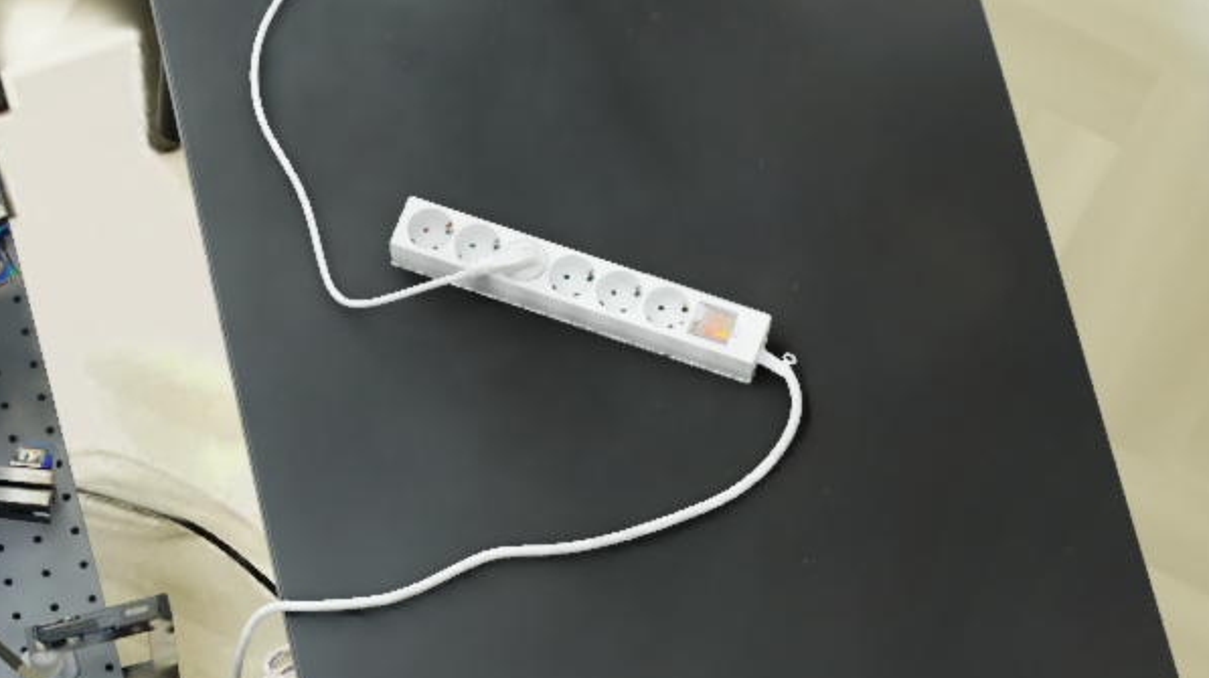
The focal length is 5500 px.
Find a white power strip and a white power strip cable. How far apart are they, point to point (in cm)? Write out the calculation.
White power strip: pixel (730, 339), depth ≈ 454.3 cm
White power strip cable: pixel (790, 383), depth ≈ 455.1 cm
Gap in the image plane ≈ 6.3 cm
Depth gap = 455.1 - 454.3 = 0.8 cm
Distance = sqrt(gap in the image plane^2 + depth gap^2) = sqrt(6.3^2 + 0.8^2) = 6.4 cm
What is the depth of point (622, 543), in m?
4.507
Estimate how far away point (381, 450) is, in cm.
454.3
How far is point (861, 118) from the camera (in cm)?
468.0
